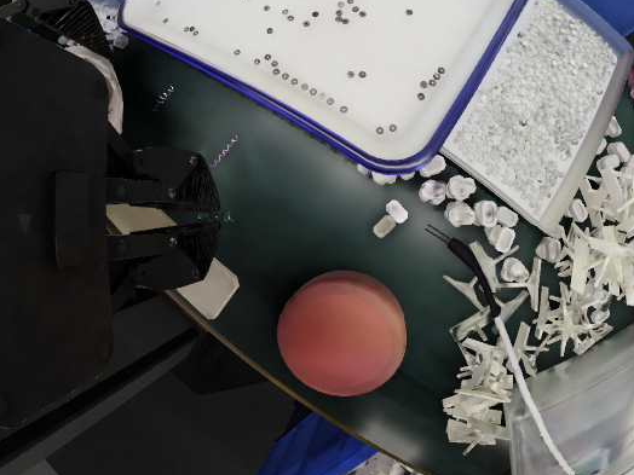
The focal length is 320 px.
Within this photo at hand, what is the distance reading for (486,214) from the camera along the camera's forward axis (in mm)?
164

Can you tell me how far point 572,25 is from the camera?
0.140 meters

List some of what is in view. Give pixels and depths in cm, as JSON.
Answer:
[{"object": "small light grey tray", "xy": [624, 59], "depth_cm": 13.2}, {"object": "off-white plastic bracket", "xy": [482, 430], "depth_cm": 15.4}]

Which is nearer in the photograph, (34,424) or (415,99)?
(415,99)

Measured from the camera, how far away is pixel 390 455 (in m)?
0.214

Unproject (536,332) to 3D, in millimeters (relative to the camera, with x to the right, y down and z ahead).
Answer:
(145, 65, 175)

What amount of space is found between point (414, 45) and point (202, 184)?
15.8cm

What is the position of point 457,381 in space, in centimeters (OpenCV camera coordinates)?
(9.8, 10.2, 19.8)

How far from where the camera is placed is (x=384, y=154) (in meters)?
0.176

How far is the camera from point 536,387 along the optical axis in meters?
0.167

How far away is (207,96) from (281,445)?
0.792 meters

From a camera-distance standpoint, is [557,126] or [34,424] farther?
[34,424]

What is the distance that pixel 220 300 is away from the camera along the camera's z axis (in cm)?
22.4

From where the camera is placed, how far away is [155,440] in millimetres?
1276

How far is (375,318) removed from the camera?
0.587 ft

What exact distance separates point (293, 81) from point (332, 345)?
170mm

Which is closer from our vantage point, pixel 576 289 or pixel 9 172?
pixel 9 172

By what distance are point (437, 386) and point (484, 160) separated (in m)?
0.155
